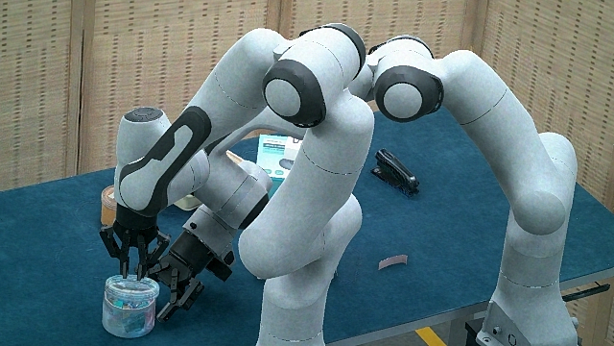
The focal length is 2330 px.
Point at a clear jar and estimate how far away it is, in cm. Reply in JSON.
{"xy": [112, 322], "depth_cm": 428.0}
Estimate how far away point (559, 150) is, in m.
4.239
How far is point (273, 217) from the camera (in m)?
3.930
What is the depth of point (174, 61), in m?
5.359
